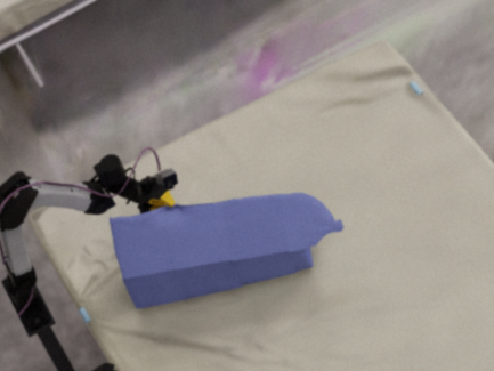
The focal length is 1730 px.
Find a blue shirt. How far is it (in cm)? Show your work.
Location: (228, 257)
Opposite edges: (118, 264), (334, 219)
Size in pixels = √((334 - 118)² + (264 - 219)²) = 221 px
True size ≈ 57.2 cm
Distance from the camera = focal length × true size / size in pixels = 1730 × 57.2 / 221 = 447.8 cm
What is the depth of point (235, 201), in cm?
448.1
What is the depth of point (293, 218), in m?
4.47
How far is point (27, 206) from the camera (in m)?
4.41
